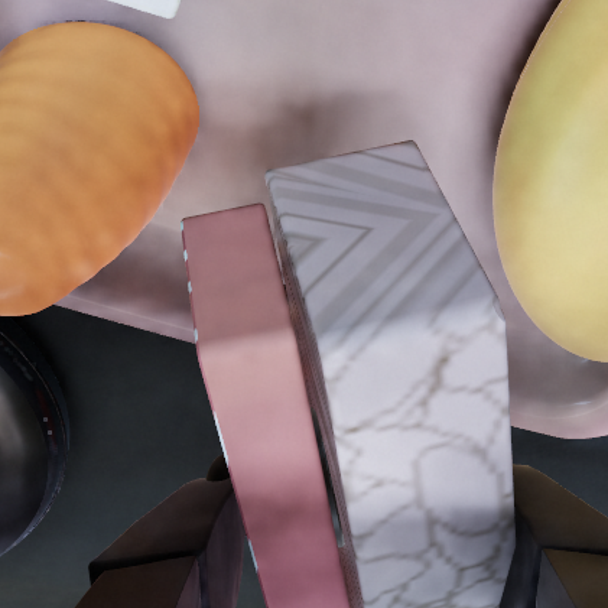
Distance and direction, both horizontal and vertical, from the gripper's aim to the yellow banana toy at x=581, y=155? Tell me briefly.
About 3.2 centimetres to the right and 4.7 centimetres up.
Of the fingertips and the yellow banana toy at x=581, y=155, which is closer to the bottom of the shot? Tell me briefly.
The fingertips are nearer the bottom of the shot than the yellow banana toy at x=581, y=155.
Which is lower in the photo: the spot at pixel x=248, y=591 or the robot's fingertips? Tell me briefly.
The spot at pixel x=248, y=591 is lower in the photo.
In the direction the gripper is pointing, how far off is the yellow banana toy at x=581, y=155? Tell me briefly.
Close to 1.4 centimetres.
